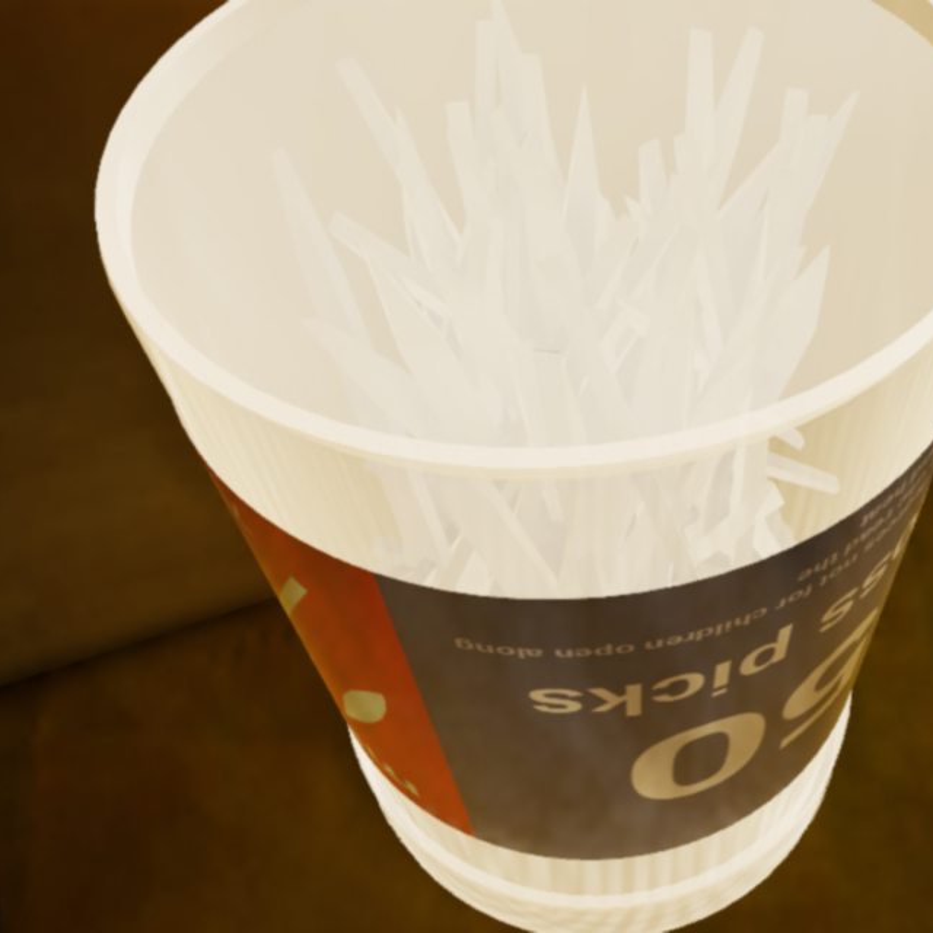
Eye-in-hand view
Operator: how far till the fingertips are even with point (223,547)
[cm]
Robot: Approximately 6.3 cm.
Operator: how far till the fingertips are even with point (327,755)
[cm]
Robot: Approximately 4.7 cm.
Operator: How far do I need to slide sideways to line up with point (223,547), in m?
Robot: 0.041 m to the left.
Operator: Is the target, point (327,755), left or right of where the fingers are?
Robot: Left.
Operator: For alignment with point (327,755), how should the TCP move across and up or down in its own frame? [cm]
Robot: 2.7 cm to the left, 2.5 cm down.
